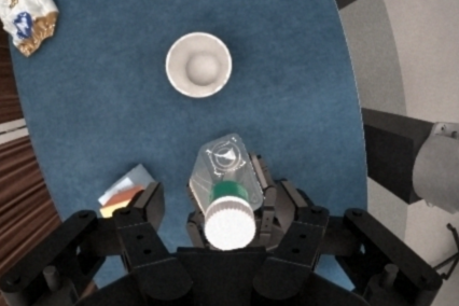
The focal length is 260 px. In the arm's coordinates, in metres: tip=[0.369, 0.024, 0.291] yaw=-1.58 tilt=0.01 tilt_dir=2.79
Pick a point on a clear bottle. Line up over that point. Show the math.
Clear bottle: pixel (213, 164)
Where the gripper would land: (219, 129)
Offset right in the picture ~ -0.006 m
Offset up in the picture ~ -0.007 m
Picture right, in the arm's axes = (cos(yaw), sin(yaw)) = (cos(-1.58), sin(-1.58)) = (-0.009, -1.000)
Picture up, in the arm's axes = (-sin(yaw), cos(yaw)) = (1.000, -0.009)
Move = offset right * picture right + offset up * picture up = -0.006 * (-0.009, -1.000) + (-0.007) * (1.000, -0.009) = (-0.007, 0.006) m
Goal = tip + move = (0.369, 0.024) + (-0.007, 0.006) = (0.362, 0.030) m
Length of the move = sqrt((-0.007)**2 + 0.006**2) = 0.009 m
Lined up before moving (within 0.02 m)? 0.009 < 0.02, so yes
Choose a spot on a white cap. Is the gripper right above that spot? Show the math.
White cap: pixel (221, 220)
Where the gripper would land: (219, 129)
Offset right in the picture ~ 0.001 m
Offset up in the picture ~ -0.024 m
Picture right, in the arm's axes = (cos(yaw), sin(yaw)) = (cos(-1.58), sin(-1.58)) = (-0.009, -1.000)
Picture up, in the arm's axes = (-sin(yaw), cos(yaw)) = (1.000, -0.009)
Move = offset right * picture right + offset up * picture up = 0.001 * (-0.009, -1.000) + (-0.024) * (1.000, -0.009) = (-0.024, -0.001) m
Goal = tip + move = (0.369, 0.024) + (-0.024, -0.001) = (0.345, 0.023) m
Length of the move = sqrt((-0.024)**2 + (-0.001)**2) = 0.024 m
Lined up (within 0.02 m)? 0.024 >= 0.02, so no
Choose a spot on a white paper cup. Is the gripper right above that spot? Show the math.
White paper cup: pixel (195, 61)
Where the gripper would land: (219, 129)
Offset right in the picture ~ -0.034 m
Offset up in the picture ~ 0.101 m
Picture right, in the arm's axes = (cos(yaw), sin(yaw)) = (cos(-1.58), sin(-1.58)) = (-0.009, -1.000)
Picture up, in the arm's axes = (-sin(yaw), cos(yaw)) = (1.000, -0.009)
Move = offset right * picture right + offset up * picture up = -0.034 * (-0.009, -1.000) + 0.101 * (1.000, -0.009) = (0.101, 0.033) m
Goal = tip + move = (0.369, 0.024) + (0.101, 0.033) = (0.470, 0.057) m
Length of the move = sqrt(0.101**2 + 0.033**2) = 0.106 m
Lined up (within 0.02 m)? 0.106 >= 0.02, so no
